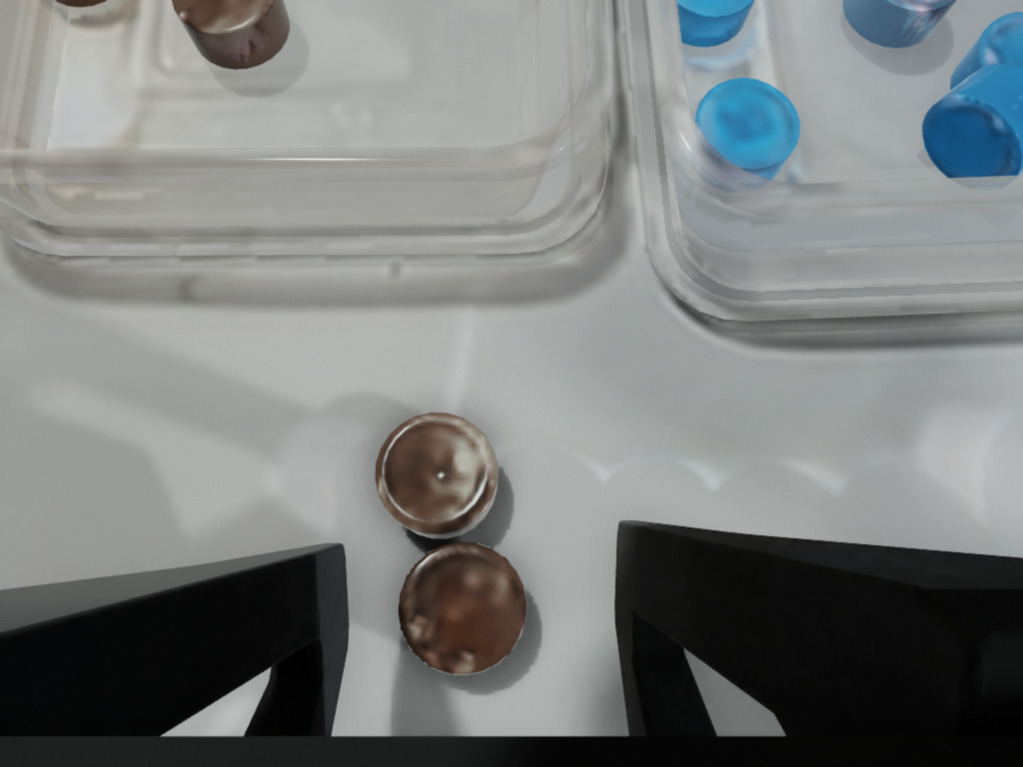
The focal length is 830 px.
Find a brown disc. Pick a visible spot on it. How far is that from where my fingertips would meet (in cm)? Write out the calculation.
Where the fingertips would meet: pixel (481, 579), depth ≈ 11.0 cm
Brown disc: pixel (446, 625), depth ≈ 12.5 cm
Ahead = object depth − fingertip depth = 12.5 − 11.0 = 1.5 cm
Right of the fingertips ≈ -0.6 cm
Down from the fingertips ≈ 1.1 cm
Total distance = √(ahead² + right² + down²) = √(1.5² + (-0.6)² + 1.1²) = 2.0 cm
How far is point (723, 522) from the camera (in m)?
0.142
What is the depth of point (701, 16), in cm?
15.5
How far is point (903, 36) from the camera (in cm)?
16.0
